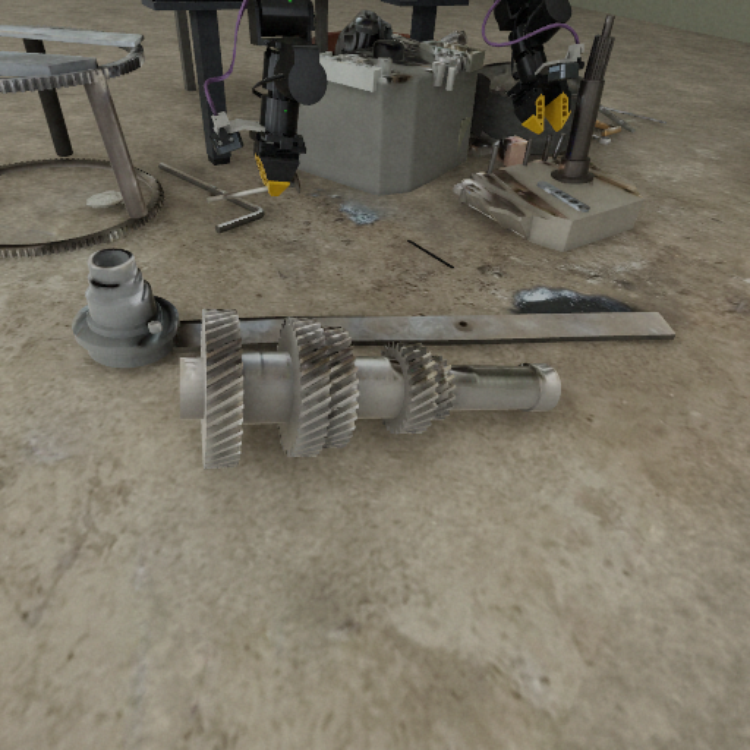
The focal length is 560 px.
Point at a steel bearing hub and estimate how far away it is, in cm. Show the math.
Position in the image: (119, 289)
Opposite edges: (87, 276), (156, 361)
Apparent span = √((156 - 87)² + (361 - 276)²) = 109 px
Physical span ≈ 13.0 cm
Depth = focal length × physical span / apparent span = 560 × 13.0 / 109 = 66.8 cm
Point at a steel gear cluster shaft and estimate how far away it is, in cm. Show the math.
Position in the image: (406, 378)
Opposite edges: (180, 389), (561, 389)
Apparent span = 561 - 180 = 381 px
Physical span ≈ 42.8 cm
Depth = focal length × physical span / apparent span = 560 × 42.8 / 381 = 62.9 cm
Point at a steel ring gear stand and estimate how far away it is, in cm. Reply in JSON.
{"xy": [69, 72], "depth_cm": 81.6}
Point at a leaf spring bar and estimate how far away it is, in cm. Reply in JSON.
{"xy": [529, 331], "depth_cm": 82.9}
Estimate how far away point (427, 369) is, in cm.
59.4
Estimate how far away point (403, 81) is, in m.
1.076
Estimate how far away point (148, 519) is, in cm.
55.5
